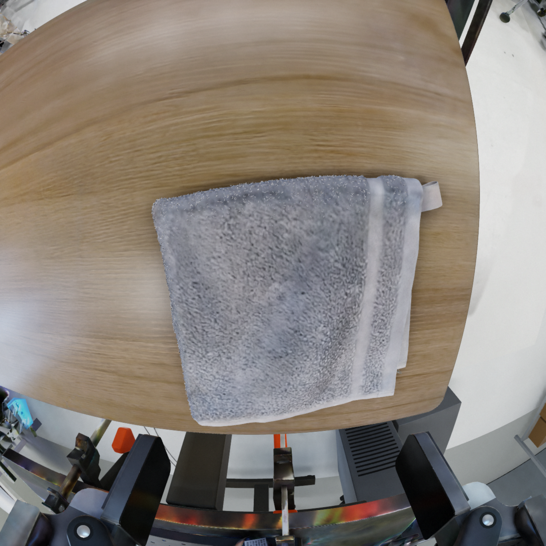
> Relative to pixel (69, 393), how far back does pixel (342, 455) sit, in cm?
about 69.6 centimetres
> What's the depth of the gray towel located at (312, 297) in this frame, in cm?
about 16.0 centimetres
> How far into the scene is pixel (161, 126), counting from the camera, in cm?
about 15.7 centimetres
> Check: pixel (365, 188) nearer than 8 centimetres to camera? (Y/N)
N
